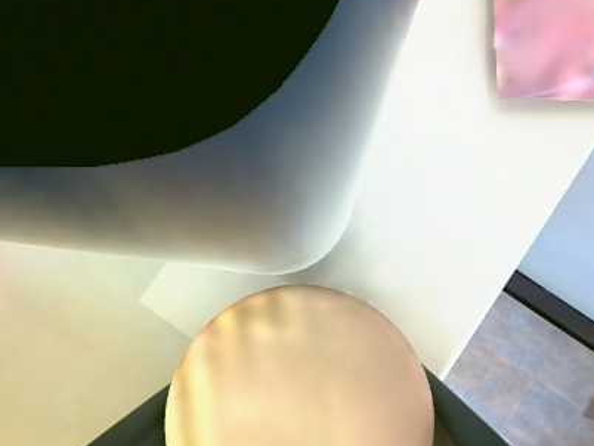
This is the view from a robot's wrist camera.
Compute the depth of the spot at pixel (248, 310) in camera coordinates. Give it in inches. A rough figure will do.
Roughly 3 in from the viewpoint.
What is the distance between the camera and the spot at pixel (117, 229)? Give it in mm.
Close to 24 mm.
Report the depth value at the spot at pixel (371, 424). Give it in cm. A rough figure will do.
7 cm, roughly.
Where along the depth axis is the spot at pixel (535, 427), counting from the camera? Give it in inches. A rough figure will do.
I'd say 31 in.
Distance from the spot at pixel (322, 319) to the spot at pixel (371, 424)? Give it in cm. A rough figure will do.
Close to 3 cm.
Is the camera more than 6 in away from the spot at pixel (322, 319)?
no
